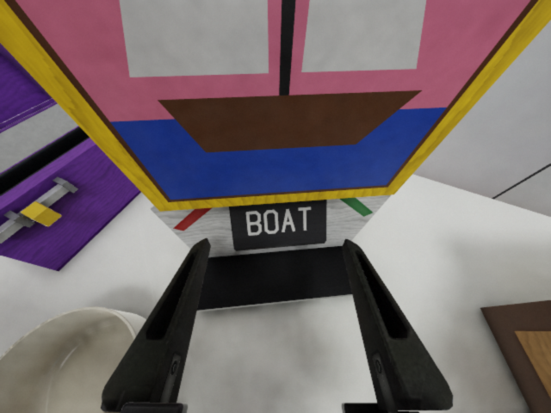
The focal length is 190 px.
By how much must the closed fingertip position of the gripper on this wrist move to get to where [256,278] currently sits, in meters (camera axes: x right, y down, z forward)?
(-0.021, 0.055, 0.094)

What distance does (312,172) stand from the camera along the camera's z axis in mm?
88

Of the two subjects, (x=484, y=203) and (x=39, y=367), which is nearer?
(x=39, y=367)

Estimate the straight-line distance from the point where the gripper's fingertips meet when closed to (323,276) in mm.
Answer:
123

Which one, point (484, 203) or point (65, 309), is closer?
point (65, 309)

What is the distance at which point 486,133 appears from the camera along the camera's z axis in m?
0.247

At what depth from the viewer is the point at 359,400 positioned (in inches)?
6.90

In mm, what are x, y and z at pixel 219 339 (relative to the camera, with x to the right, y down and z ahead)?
(-58, 137, 199)

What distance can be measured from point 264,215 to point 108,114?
0.090 meters

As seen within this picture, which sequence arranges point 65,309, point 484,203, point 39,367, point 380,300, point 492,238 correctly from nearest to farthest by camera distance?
1. point 380,300
2. point 39,367
3. point 65,309
4. point 492,238
5. point 484,203

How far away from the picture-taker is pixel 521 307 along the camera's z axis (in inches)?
7.09

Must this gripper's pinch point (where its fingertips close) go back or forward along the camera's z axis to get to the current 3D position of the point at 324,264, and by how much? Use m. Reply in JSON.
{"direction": "forward", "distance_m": 0.104}

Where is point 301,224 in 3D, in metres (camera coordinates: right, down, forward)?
(0.018, 0.013, 0.134)

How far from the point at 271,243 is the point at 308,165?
0.228 ft

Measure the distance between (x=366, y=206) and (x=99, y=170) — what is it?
11.86 inches

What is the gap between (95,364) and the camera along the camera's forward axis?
182 mm

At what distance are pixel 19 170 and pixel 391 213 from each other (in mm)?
449

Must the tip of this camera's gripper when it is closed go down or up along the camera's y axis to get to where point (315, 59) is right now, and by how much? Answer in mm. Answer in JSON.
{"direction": "up", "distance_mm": 64}

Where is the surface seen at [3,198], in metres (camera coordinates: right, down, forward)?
(-0.252, -0.008, 0.179)

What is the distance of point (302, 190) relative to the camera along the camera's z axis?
0.099 m

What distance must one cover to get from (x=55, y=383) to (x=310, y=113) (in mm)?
303

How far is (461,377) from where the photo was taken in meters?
0.185

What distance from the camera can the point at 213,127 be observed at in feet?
0.211

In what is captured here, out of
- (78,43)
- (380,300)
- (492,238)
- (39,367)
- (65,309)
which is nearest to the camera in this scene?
(78,43)

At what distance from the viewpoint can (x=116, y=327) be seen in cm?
19.8

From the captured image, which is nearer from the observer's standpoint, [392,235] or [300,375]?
[300,375]

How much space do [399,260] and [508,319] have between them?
0.327ft
